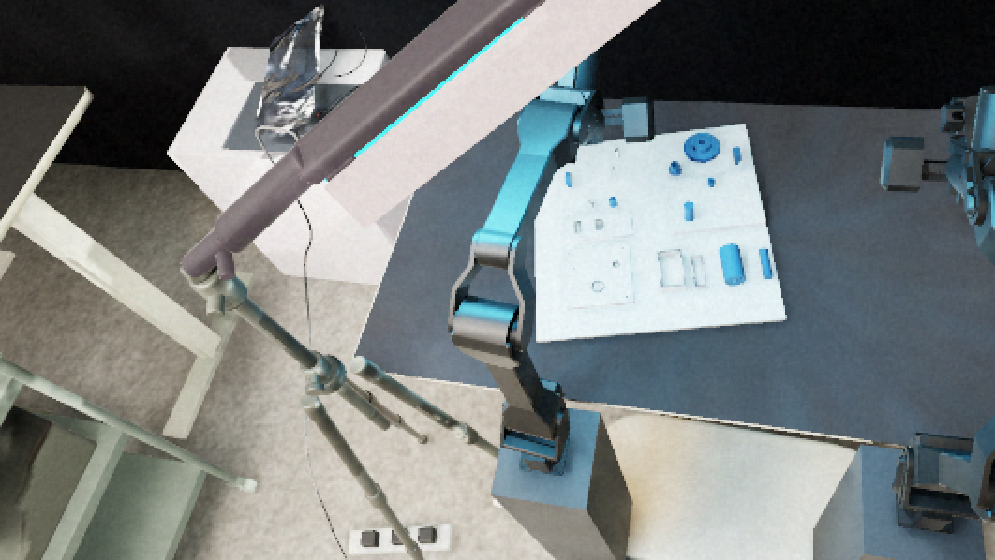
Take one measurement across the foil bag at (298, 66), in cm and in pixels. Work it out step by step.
Actual size ≈ 13.3 cm
Edge pixels: (268, 61), (320, 71)
Size in the image = √((320 - 268)² + (71 - 61)²) = 53 px
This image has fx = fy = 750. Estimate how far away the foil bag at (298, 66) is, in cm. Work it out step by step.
Depth = focal length × actual size / size in the image = 750 × 13.3 / 53 = 188.2 cm
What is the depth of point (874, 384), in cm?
106.4
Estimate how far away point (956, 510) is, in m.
0.879
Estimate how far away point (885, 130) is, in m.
1.292
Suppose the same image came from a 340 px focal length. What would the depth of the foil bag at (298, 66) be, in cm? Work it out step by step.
Depth = focal length × actual size / size in the image = 340 × 13.3 / 53 = 85.3 cm
